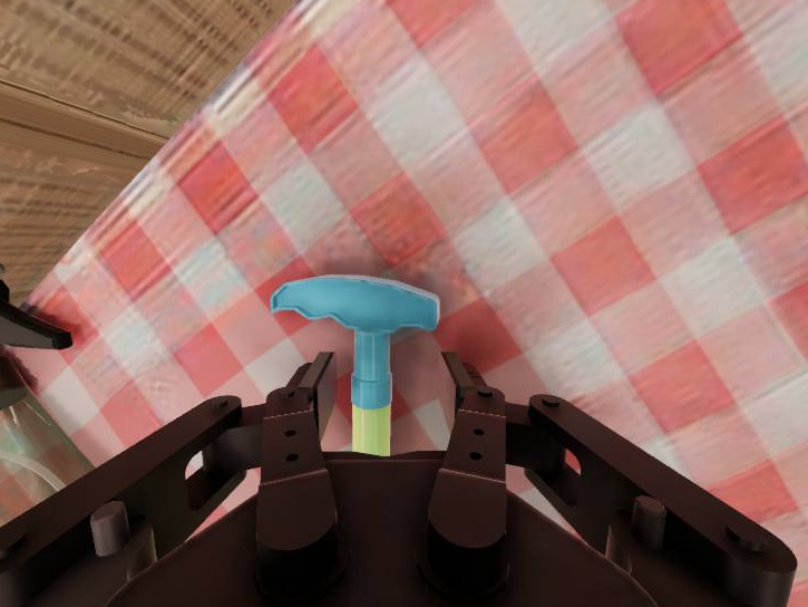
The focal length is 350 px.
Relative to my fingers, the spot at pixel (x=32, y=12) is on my left.
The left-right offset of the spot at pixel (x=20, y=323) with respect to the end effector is 0.189 metres left.
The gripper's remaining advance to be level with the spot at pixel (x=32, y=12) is 0.190 metres.
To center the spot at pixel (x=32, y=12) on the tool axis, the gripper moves 0.296 metres left and 0.239 metres up.
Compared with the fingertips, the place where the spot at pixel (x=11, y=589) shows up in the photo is lower.
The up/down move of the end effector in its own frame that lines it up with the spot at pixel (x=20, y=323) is 0.015 metres up.
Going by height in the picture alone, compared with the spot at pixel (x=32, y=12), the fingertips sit lower.
